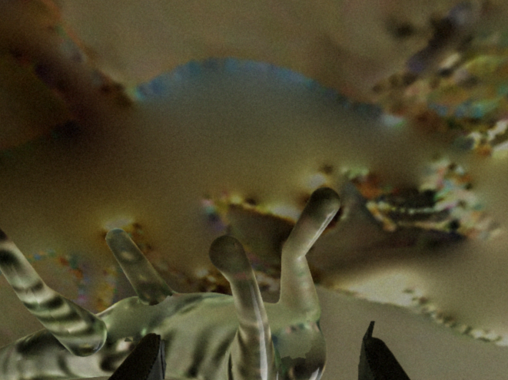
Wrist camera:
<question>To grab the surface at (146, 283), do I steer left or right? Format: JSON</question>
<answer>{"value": "left"}</answer>
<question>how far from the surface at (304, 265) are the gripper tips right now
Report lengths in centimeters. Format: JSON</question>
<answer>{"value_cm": 3.2}</answer>
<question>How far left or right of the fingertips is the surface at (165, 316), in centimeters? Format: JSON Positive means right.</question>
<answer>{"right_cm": -2.8}</answer>
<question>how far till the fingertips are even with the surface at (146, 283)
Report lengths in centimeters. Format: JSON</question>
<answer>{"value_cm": 2.6}</answer>
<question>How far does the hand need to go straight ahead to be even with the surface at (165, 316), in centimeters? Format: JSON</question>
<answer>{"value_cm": 2.2}</answer>
